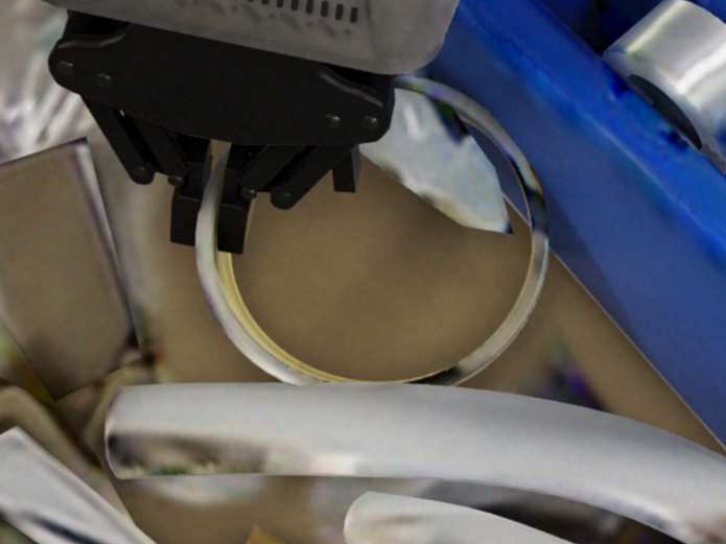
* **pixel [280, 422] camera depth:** 75.2 centimetres
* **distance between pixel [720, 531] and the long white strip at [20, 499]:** 19.1 centimetres
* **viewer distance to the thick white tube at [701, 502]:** 73.1 centimetres
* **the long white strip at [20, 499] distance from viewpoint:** 77.0 centimetres
